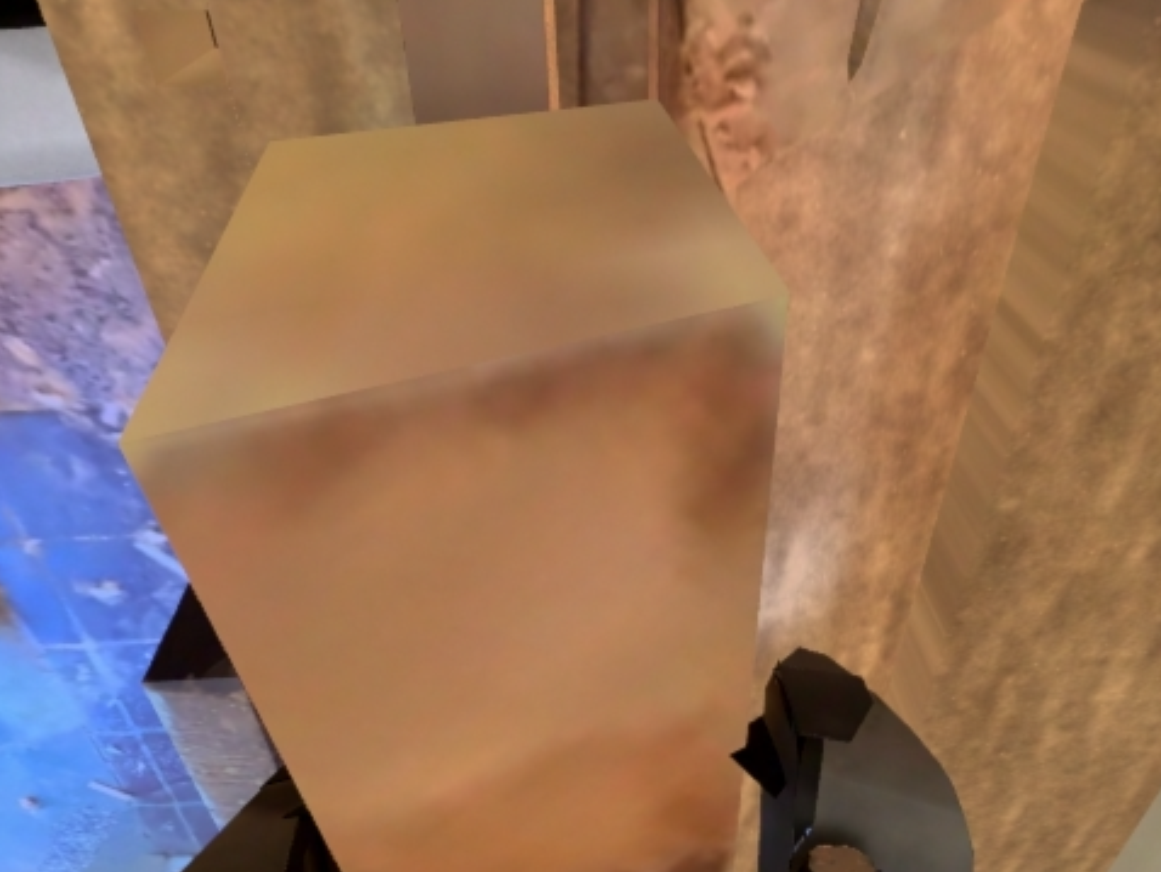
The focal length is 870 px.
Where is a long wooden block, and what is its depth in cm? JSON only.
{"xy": [540, 387], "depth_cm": 6.8}
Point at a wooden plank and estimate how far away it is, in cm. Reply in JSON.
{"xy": [472, 47], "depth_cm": 11.5}
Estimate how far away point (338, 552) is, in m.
0.07
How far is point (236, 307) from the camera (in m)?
0.08
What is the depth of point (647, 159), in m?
0.10
